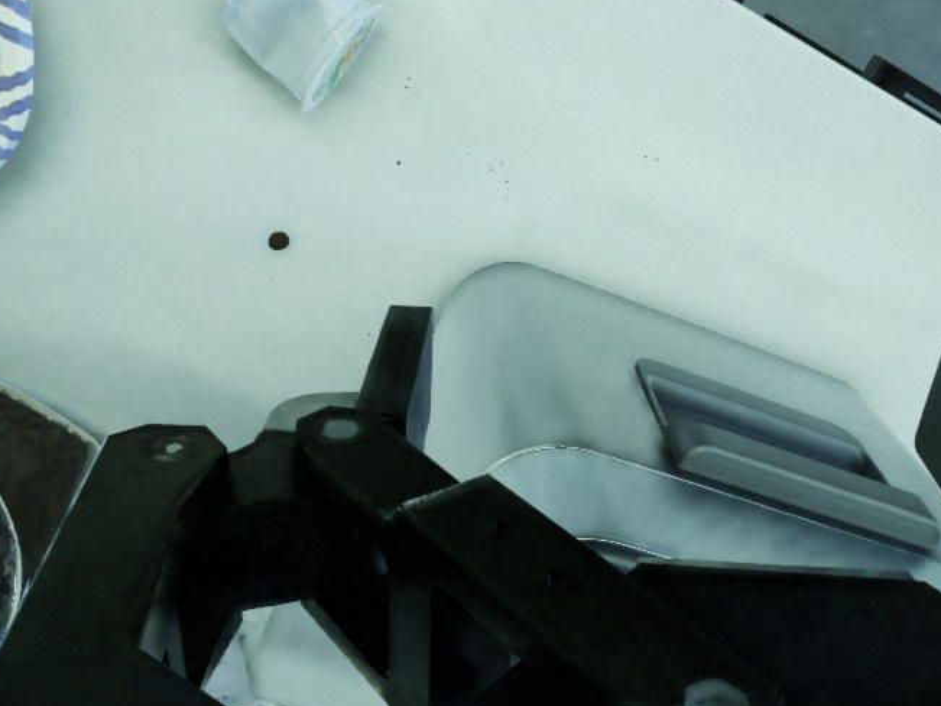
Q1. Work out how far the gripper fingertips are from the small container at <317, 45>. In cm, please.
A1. 24.0

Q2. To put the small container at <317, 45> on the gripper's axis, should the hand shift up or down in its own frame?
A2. up

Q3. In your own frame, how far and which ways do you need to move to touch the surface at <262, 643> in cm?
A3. left 17.7, down 31.7 and forward 25.2

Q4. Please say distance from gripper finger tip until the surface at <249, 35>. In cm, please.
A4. 26.7

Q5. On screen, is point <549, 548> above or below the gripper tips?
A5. below

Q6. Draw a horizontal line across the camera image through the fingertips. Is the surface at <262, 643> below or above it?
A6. below

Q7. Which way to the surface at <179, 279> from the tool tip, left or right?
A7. left

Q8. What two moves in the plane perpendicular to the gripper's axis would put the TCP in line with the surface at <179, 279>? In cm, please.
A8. left 18.5 and down 8.9

